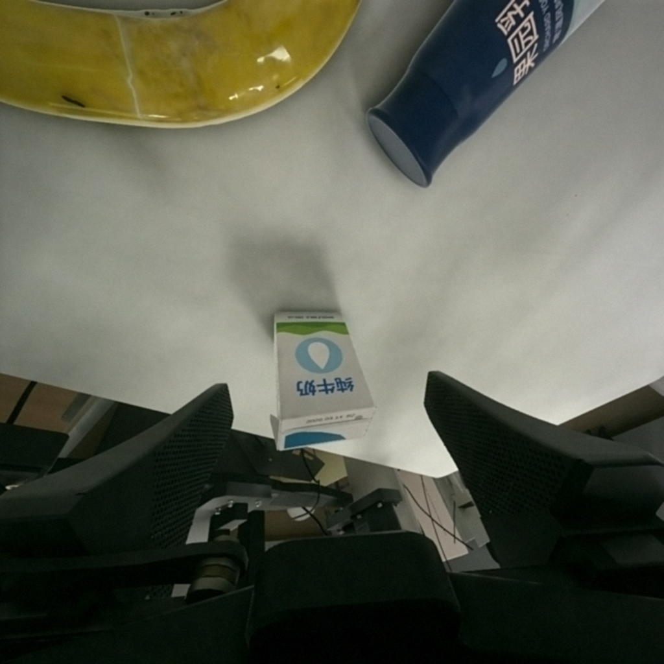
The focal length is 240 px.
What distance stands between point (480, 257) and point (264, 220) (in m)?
0.193

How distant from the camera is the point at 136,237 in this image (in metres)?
0.157

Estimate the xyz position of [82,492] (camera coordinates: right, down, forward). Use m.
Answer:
(-0.050, 0.032, 0.049)

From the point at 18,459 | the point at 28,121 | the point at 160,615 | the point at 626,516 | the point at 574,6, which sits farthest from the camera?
the point at 18,459

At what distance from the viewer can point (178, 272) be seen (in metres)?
0.177

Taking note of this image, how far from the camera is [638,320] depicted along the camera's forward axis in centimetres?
36.3

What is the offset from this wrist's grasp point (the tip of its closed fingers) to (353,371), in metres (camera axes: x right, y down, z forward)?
(0.017, -0.001, 0.056)

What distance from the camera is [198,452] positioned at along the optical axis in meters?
0.091

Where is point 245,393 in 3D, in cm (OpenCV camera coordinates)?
(-10.1, 7.2, 28.4)

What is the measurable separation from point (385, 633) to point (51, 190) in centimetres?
22.1

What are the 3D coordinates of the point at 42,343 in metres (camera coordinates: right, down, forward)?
(-0.228, 0.009, 0.191)

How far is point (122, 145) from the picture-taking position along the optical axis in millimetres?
128

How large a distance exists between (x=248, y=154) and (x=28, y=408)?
1.854 m

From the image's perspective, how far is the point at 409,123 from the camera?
0.364 ft

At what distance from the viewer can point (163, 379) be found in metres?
0.243

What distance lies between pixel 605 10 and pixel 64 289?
36.6 cm

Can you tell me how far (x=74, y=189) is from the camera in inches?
5.32

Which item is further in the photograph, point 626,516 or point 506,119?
point 506,119

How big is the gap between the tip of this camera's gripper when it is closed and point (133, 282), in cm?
16.5

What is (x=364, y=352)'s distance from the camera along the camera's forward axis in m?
0.280

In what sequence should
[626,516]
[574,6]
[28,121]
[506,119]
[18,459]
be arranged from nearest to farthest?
[626,516] < [574,6] < [28,121] < [506,119] < [18,459]

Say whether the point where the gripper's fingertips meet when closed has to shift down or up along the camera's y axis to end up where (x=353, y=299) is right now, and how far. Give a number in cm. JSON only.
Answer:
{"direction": "up", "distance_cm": 6.0}

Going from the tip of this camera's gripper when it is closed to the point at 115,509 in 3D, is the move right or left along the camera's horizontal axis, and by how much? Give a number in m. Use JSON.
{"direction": "left", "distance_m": 0.048}

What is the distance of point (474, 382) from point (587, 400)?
0.409m

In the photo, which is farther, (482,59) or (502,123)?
(502,123)

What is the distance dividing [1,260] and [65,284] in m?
0.029

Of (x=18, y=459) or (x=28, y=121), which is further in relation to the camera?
(x=18, y=459)
